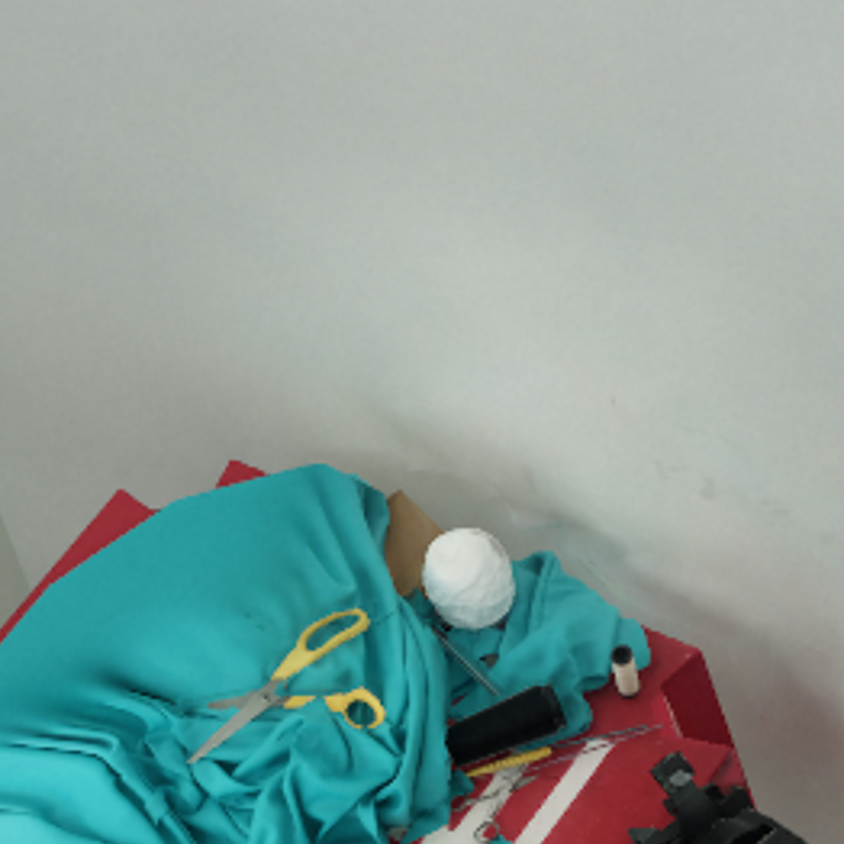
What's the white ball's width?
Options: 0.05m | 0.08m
0.08m
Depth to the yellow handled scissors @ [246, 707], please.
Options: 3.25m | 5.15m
3.25m
